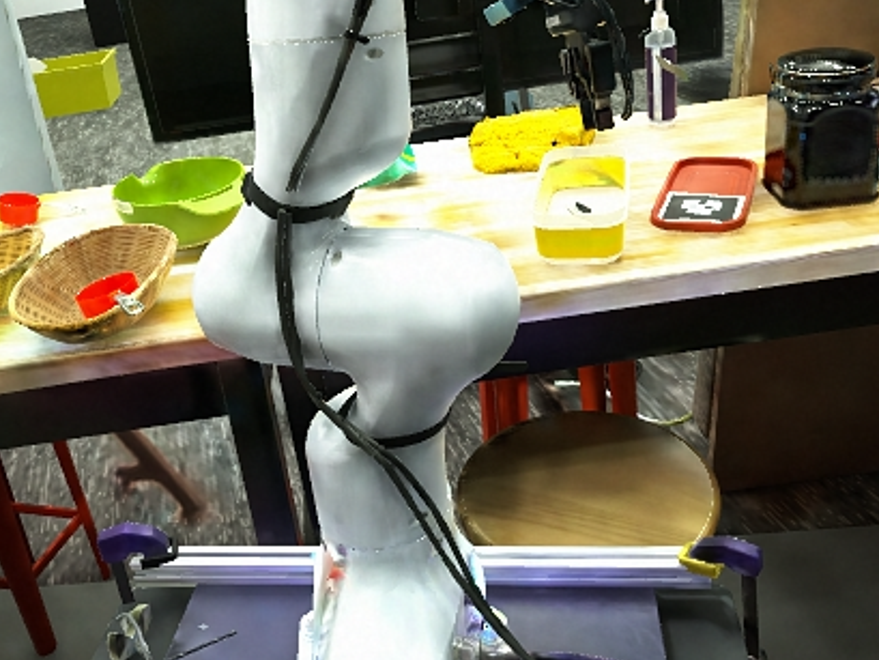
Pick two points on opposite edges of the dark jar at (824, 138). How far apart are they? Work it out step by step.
True size ≈ 19.5 cm
Edges: (820, 208), (830, 47)
Apparent size = √((830 - 820)² + (208 - 47)²) = 161 px
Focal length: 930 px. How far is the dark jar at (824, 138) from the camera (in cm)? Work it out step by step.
Distance from the camera = focal length · true size / apparent size = 930 · 19.5 / 161 = 112.6 cm
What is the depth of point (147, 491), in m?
2.377
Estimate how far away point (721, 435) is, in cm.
202.1
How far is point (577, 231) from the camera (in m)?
1.062
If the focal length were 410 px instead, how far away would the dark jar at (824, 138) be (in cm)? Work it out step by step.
Distance from the camera = focal length · true size / apparent size = 410 · 19.5 / 161 = 49.7 cm
